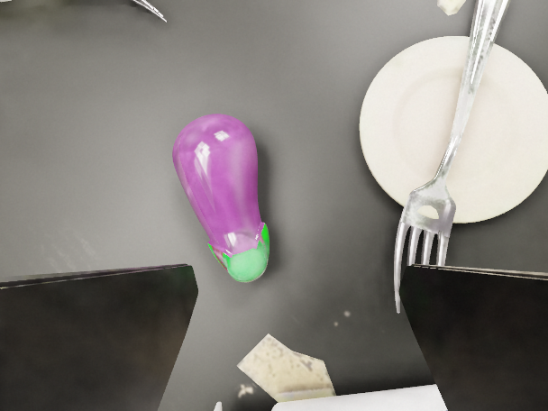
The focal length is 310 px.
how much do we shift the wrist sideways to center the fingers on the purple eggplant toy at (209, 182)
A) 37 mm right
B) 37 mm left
B
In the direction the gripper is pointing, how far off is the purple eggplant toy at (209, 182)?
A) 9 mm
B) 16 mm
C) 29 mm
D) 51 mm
D
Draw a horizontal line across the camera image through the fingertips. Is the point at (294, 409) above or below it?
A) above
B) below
B
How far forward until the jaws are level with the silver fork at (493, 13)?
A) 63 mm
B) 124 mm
B
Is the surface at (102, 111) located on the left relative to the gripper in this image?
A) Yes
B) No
A
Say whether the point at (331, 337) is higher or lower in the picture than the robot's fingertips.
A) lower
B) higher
A
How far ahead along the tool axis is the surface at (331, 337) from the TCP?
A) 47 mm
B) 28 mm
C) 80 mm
B
